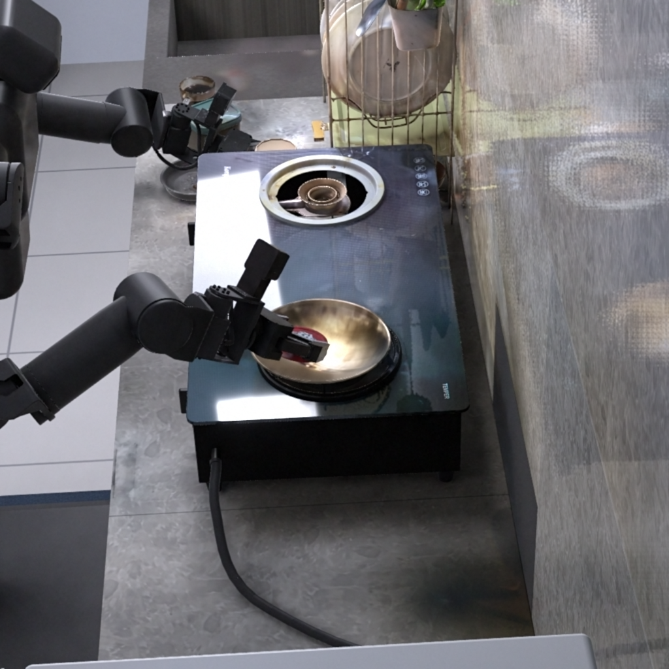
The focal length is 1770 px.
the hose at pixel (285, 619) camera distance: 2.4 meters
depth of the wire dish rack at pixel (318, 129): 3.2 meters
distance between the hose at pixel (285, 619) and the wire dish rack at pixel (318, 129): 1.1 meters
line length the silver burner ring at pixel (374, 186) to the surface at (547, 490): 0.9 meters
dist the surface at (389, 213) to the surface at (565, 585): 1.0 meters
